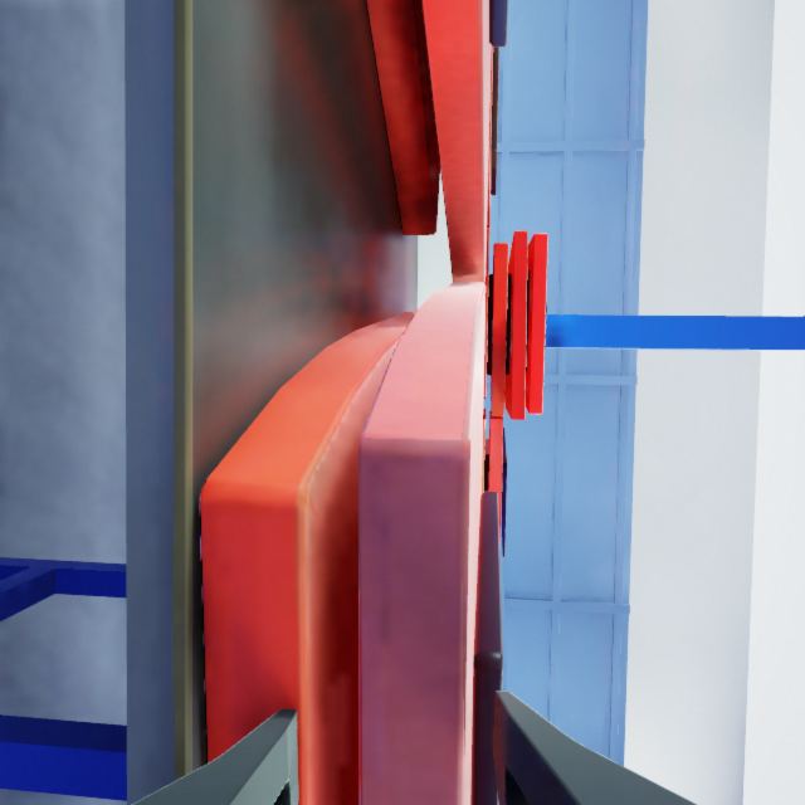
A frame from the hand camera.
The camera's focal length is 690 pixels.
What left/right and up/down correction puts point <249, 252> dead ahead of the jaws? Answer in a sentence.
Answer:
Adjust 3.4cm to the left and 9.3cm up.
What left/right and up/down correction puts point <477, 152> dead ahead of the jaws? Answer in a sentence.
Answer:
Adjust 3.4cm to the right and 13.8cm up.
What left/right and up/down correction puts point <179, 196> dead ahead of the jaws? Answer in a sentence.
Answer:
Adjust 3.9cm to the left and 10.2cm up.
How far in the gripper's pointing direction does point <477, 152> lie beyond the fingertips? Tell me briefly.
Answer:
Estimated 19.8cm.
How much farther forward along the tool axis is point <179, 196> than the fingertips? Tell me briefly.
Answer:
Something like 0.7cm.
